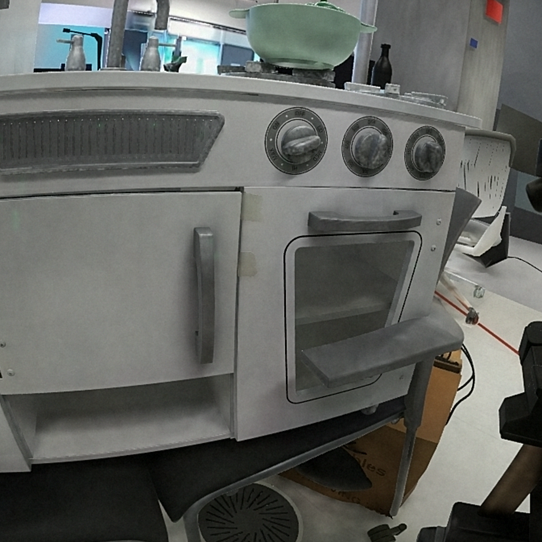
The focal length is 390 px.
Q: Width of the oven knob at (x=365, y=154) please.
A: 3.0 cm.
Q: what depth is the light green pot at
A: 31.8 cm.
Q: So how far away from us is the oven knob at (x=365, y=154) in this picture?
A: 35.4 cm.
